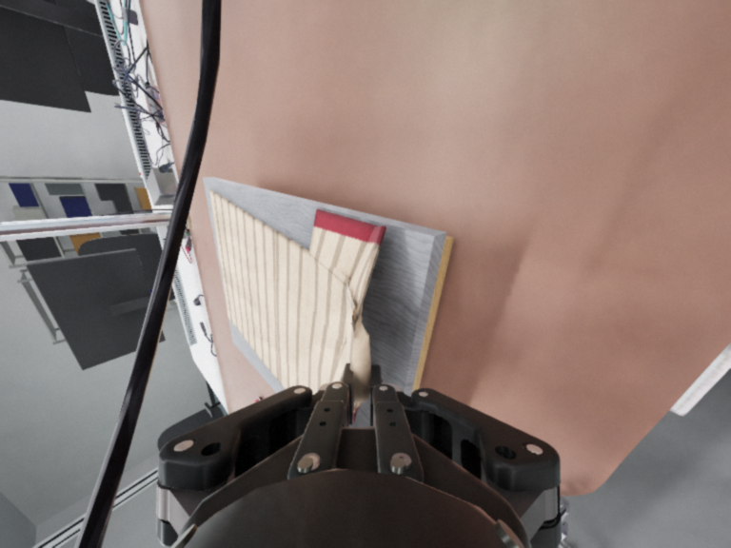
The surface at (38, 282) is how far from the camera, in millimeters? about 1048 mm
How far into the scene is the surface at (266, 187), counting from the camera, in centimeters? about 47.1 cm
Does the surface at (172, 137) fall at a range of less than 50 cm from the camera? no
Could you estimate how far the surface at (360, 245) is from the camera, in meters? about 0.203 m
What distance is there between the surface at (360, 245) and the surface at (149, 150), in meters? about 1.362 m
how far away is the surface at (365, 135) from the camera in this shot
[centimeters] about 29.0 cm
